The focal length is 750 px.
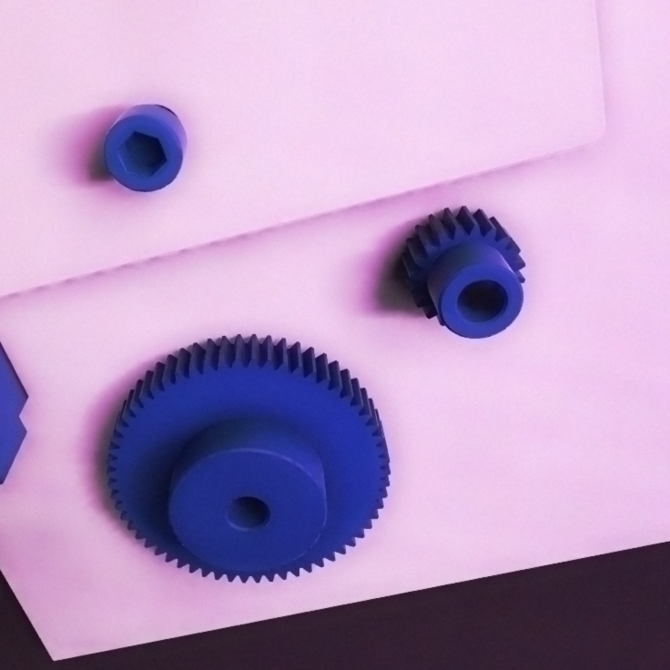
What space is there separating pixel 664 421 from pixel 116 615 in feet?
0.473

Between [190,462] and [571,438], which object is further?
[571,438]

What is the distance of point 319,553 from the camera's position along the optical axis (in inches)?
7.11

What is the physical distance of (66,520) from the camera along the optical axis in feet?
0.600

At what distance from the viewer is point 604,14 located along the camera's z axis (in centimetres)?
13.4

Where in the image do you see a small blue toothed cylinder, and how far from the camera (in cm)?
(445, 259), 14.1 cm

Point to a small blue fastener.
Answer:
(150, 162)

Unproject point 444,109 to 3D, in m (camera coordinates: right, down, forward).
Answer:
(0.018, -0.038, 0.127)

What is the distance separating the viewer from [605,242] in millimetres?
157

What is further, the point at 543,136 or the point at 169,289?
the point at 169,289

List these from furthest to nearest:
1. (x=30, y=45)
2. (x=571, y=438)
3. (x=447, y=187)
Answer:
(x=571, y=438) → (x=447, y=187) → (x=30, y=45)

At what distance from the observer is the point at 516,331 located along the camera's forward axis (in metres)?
0.166

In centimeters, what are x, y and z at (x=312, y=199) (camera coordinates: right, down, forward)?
(-0.4, -2.4, 13.3)

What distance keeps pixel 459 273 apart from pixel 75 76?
7.4cm

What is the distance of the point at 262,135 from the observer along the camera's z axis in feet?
0.413

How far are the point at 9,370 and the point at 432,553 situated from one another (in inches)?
4.40

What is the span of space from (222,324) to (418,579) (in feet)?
0.290

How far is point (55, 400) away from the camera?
16.6cm

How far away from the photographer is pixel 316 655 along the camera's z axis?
22.3 centimetres
